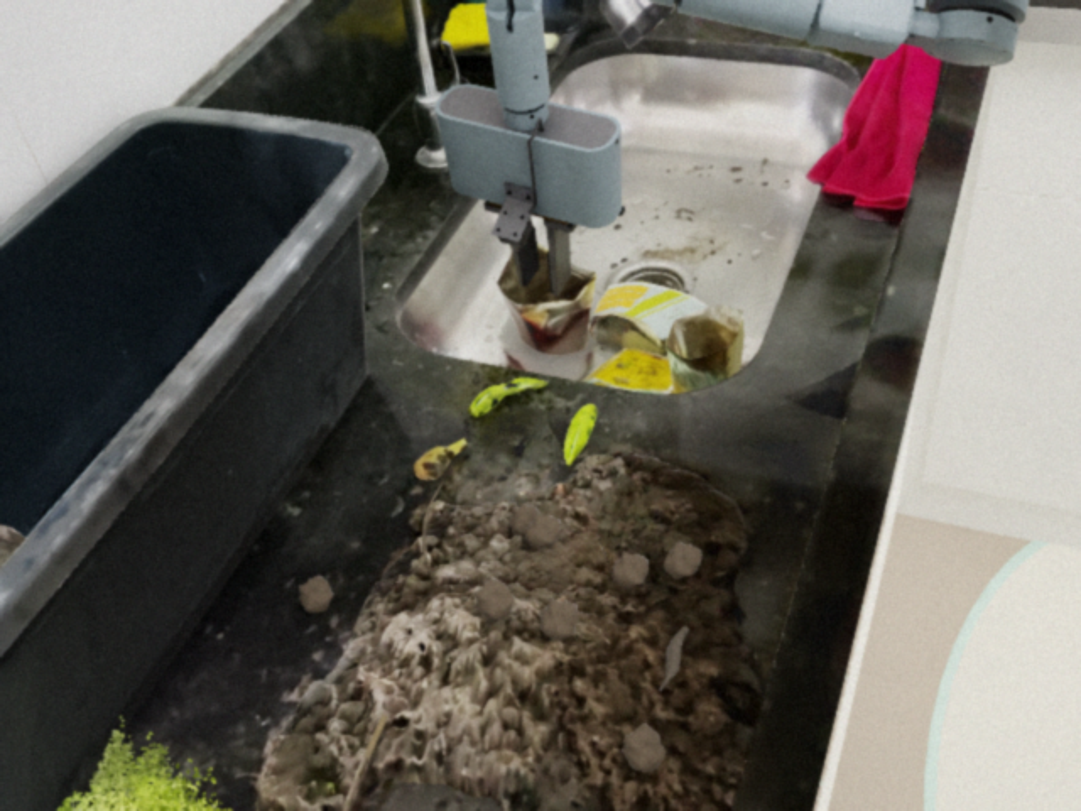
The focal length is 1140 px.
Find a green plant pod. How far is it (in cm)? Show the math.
Location: (519, 384)
Endpoints: (468, 409), (534, 378)
Span in pixels = √((534 - 468)² + (409 - 378)²) = 73 px
True span ≈ 6.0 cm
Distance = focal length × true span / span in pixels = 1140 × 6.0 / 73 = 93.7 cm
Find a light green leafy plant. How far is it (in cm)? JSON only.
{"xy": [147, 800], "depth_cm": 65.2}
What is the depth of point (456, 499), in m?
0.836
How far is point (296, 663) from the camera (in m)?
0.750
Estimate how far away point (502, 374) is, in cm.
92.7
